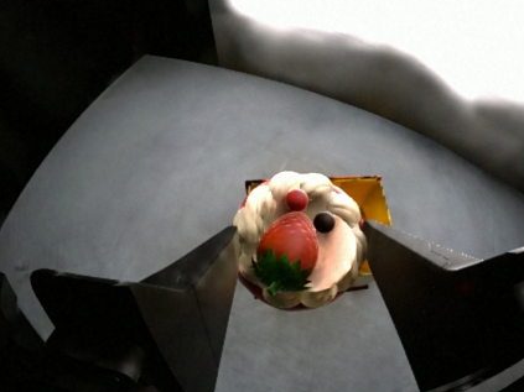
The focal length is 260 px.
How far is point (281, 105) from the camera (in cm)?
43.5
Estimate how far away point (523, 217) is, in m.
0.331
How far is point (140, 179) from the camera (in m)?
0.360
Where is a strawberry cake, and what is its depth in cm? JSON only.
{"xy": [279, 267], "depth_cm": 7.8}
